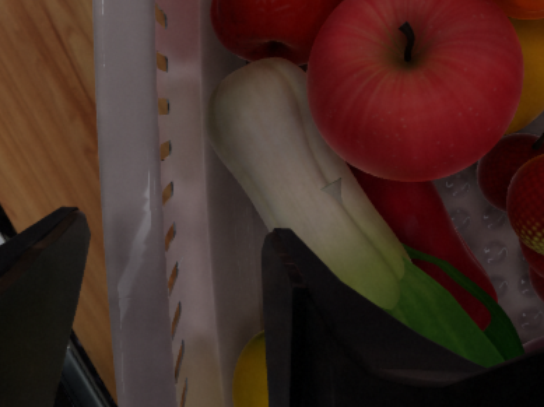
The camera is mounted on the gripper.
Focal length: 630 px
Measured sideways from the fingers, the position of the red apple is 8.7 centimeters to the right.
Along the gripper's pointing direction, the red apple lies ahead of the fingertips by 7.6 centimeters.
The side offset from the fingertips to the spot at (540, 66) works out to 13.7 centimeters to the right.
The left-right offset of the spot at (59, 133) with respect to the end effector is 7.2 centimeters to the left.
